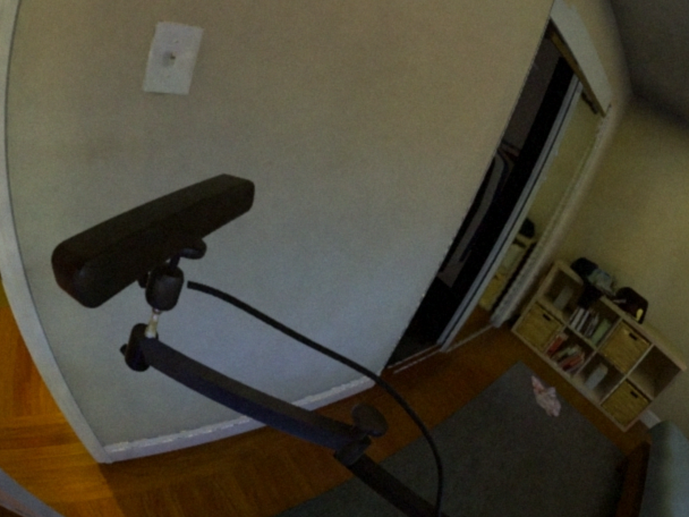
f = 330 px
In camera coordinates, the point at (260, 425) has a depth of 127 centimeters.
Measured in 3D, the distance from the point at (61, 393) to the point at (411, 312) is 136 centimeters.
The direct distance between the point at (260, 425) and the point at (171, 99) works out to 129 centimeters.
distance from the point at (228, 306) to the point at (75, 477) is roughly 101 centimeters
The point at (411, 312) appears at a camera distance of 142 centimeters.
Seen from the camera, the point at (418, 186) lies at a depth of 95 centimeters.
Depth-wise, of the point at (75, 477) and the point at (171, 99), the nearer is the point at (171, 99).
